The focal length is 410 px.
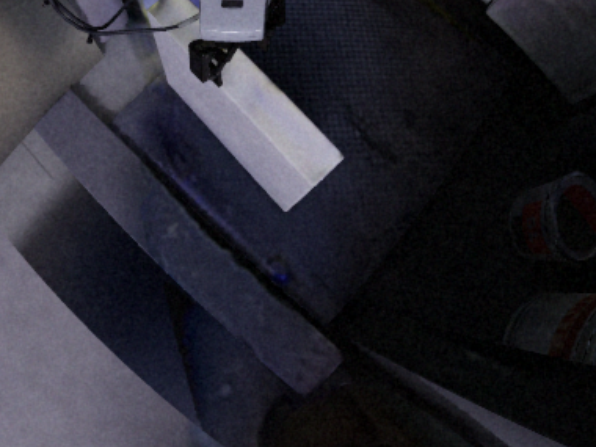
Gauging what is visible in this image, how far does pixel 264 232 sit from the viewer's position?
87.3 centimetres

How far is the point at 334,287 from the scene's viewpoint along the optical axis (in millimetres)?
886

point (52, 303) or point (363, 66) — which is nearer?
point (52, 303)

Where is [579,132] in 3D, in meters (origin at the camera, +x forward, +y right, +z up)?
(0.852, 0.711, 0.203)

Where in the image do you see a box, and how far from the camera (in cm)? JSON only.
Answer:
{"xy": [532, 21], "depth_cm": 72.2}

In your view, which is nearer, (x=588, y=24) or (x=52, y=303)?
(x=588, y=24)

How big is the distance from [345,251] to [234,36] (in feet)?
1.990

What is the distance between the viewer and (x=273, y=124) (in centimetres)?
58.1

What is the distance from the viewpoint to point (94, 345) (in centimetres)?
81.7

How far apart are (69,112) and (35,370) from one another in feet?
2.020

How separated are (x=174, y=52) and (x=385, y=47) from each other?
561 millimetres

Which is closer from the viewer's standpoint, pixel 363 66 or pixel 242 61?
pixel 242 61

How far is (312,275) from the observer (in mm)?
881

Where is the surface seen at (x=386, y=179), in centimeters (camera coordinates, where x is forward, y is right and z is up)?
(92.5, 20.3, 9.7)

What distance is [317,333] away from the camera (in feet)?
2.750

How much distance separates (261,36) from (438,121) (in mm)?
705

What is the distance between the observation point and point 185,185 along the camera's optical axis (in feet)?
2.808

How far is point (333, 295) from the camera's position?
884 millimetres
